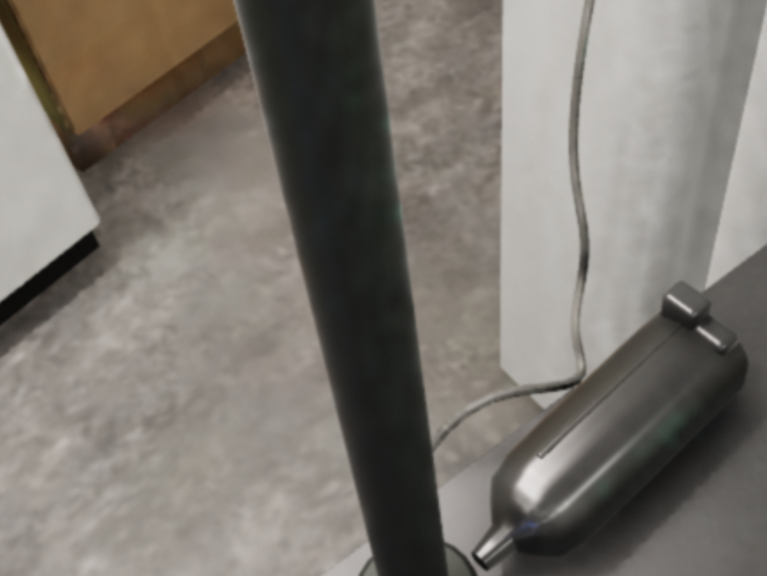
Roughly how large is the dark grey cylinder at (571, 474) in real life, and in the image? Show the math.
Real size ≈ 14.2 cm
Opposite edges: (482, 567), (721, 322)
Size in the image = √((721 - 482)² + (567 - 322)²) = 342 px
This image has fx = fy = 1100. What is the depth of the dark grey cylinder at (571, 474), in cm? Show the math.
Distance = focal length × real size / size in the image = 1100 × 14.2 / 342 = 45.7 cm
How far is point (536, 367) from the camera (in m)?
1.328
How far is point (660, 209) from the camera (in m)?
0.993
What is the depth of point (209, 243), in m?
1.630
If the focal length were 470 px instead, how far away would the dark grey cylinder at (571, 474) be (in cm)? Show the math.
Distance = focal length × real size / size in the image = 470 × 14.2 / 342 = 19.5 cm
